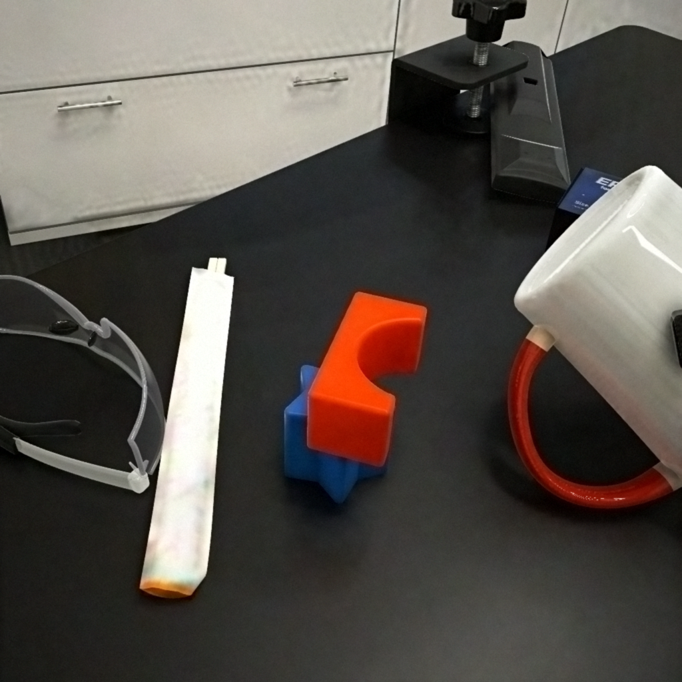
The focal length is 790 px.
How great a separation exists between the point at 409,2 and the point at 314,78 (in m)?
0.273

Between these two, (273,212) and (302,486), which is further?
(273,212)

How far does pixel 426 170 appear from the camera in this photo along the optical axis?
1.717 ft

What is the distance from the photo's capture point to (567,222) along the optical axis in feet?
1.409

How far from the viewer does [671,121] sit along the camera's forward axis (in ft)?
1.943

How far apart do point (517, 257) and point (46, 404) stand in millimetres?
265

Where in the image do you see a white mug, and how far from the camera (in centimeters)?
(569, 293), 28.4 centimeters

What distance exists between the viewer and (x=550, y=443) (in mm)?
353

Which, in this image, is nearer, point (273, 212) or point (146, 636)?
point (146, 636)

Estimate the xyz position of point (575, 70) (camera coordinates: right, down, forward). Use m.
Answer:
(0.193, -0.222, 0.653)

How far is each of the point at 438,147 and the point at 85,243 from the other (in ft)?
4.765

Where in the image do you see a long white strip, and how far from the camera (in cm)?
(209, 300), 40.5 cm

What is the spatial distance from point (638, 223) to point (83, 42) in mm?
1544

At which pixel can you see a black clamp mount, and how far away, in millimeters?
(428, 88), 586 millimeters

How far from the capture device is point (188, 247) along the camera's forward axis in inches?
17.67

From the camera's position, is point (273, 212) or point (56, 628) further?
point (273, 212)

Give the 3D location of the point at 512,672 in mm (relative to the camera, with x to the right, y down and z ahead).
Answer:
(59, 115, 275)

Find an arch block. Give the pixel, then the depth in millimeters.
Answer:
(339, 393), 273 millimeters

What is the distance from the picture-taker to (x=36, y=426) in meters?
0.325

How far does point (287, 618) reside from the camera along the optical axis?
286 mm

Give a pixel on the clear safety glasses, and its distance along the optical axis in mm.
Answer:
[18,316], 385 mm

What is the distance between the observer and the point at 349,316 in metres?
0.303
